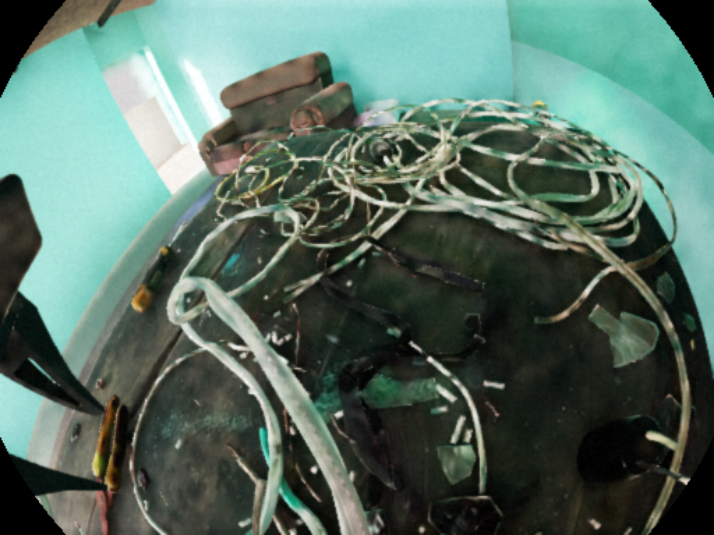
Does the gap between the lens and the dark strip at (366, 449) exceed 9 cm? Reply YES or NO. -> YES
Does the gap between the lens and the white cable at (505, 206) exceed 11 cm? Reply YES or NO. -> YES
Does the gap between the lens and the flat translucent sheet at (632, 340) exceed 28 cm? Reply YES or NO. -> NO
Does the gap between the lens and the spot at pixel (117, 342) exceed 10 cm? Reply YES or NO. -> YES
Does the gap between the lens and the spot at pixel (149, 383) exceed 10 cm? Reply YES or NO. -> YES
